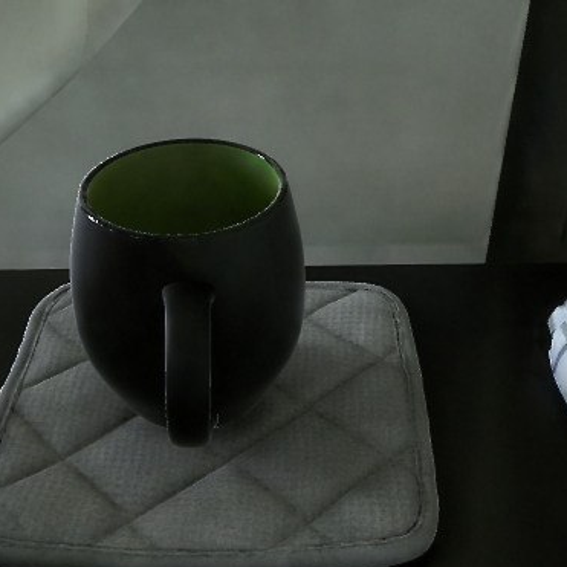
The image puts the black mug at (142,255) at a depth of 34.9 cm.
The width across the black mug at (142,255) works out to 9.9 cm.
